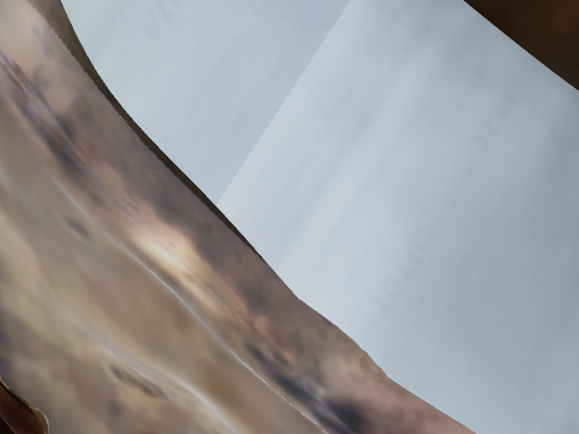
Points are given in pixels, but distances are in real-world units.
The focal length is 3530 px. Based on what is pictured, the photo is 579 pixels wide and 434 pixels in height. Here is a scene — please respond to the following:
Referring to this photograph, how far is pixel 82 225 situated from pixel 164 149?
0.102 ft

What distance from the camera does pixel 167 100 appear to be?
59.3cm

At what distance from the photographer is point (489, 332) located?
61.6cm

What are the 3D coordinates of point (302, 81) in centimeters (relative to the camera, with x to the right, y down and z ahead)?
(0.2, -2.4, 61.6)

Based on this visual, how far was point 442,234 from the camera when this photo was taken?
24.46 inches

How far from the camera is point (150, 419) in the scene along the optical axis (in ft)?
1.736

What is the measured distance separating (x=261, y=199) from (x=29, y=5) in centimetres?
5.6

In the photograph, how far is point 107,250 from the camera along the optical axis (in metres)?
0.565

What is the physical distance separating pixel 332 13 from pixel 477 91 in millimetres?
32

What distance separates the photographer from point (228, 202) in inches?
23.38

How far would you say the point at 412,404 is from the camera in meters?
0.601

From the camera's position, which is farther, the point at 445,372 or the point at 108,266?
the point at 445,372

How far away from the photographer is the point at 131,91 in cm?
58.7

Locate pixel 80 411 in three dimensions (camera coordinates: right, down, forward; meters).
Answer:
(-0.031, 0.029, 0.517)

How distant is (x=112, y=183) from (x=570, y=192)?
10.2 cm

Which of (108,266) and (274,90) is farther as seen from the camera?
(274,90)

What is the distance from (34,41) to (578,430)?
0.120 m

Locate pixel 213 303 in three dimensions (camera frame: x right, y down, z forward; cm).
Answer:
(-1.3, 1.4, 58.1)

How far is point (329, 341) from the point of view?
59.8 centimetres

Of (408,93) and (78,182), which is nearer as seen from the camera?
(78,182)

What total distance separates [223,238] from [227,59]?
0.034 m
